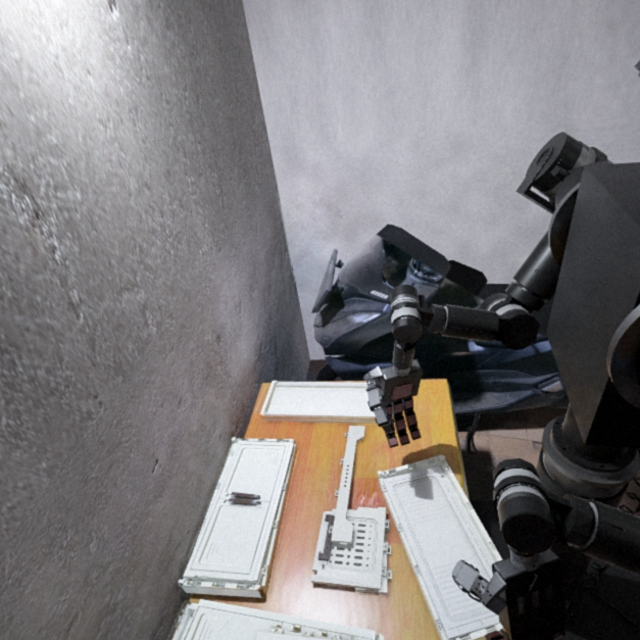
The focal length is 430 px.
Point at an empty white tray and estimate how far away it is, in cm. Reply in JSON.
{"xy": [350, 398], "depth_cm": 163.7}
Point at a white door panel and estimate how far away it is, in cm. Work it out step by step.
Pixel: (235, 519)
Opposite edges: (220, 580), (257, 441)
Size in the image = √((257 − 220)² + (580 − 441)²) = 144 px
Real size ≈ 43.7 cm
Depth = focal length × real size ÷ size in the image = 430 × 43.7 ÷ 144 = 130.5 cm
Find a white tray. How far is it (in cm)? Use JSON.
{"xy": [397, 472], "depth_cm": 131.9}
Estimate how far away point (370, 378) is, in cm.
114.8
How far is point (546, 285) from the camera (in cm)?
104.0
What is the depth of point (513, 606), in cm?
72.2
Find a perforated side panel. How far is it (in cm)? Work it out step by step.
Pixel: (379, 522)
Opposite edges: (347, 586), (355, 510)
Size in the image = √((355 − 347)² + (586 − 510)²) = 76 px
Real size ≈ 20.3 cm
Depth = focal length × real size ÷ size in the image = 430 × 20.3 ÷ 76 = 114.9 cm
